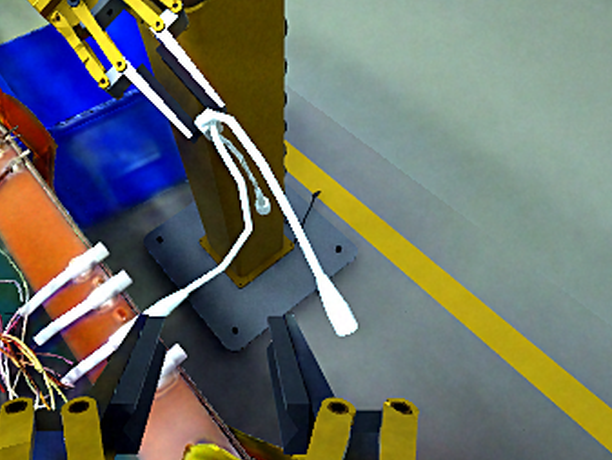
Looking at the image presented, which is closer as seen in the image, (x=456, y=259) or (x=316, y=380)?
(x=316, y=380)

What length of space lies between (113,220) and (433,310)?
37.42 inches

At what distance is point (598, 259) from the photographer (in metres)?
1.223

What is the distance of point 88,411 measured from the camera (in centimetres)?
10.3

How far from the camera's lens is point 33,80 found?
1151 mm

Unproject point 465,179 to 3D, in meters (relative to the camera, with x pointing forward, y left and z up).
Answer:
(1.345, -0.430, 0.126)

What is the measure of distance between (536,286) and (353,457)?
118.6 cm

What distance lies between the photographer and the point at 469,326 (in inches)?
43.22

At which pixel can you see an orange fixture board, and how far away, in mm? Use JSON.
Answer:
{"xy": [15, 191], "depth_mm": 343}

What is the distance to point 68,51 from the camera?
1.160 meters

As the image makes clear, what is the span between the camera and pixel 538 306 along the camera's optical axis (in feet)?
3.744

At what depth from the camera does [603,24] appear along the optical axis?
5.643ft

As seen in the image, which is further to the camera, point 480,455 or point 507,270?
point 507,270

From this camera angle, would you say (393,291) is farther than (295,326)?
Yes

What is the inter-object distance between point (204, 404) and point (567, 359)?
1.059 m

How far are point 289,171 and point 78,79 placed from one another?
720 mm

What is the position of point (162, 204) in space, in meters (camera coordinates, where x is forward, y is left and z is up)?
(1.247, 0.470, 0.068)

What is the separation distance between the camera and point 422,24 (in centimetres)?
171.8
